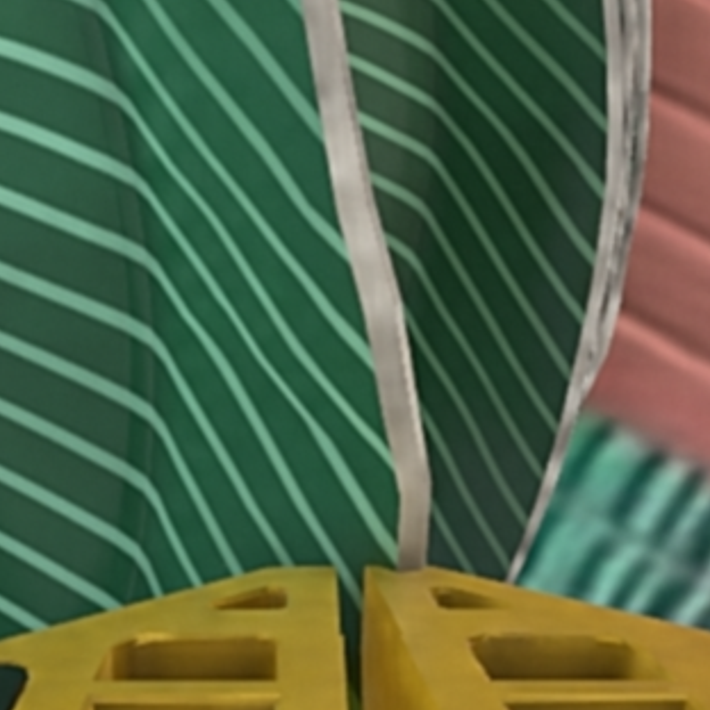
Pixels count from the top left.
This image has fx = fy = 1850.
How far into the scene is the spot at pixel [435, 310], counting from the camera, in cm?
26.9 centimeters

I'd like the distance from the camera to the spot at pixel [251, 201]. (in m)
0.139 meters

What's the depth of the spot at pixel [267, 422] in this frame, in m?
0.154 meters

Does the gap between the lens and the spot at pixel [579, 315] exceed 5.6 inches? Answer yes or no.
Yes

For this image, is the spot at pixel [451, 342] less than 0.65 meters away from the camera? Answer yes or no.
Yes

